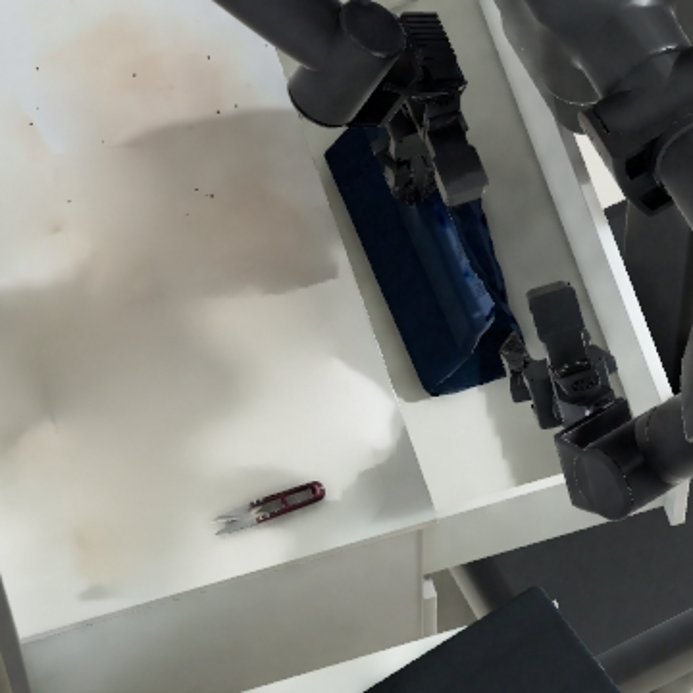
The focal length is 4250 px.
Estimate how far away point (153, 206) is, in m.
4.434
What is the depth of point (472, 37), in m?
4.736
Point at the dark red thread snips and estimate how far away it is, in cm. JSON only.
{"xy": [243, 516], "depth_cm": 427.2}
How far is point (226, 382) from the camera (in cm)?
434.4
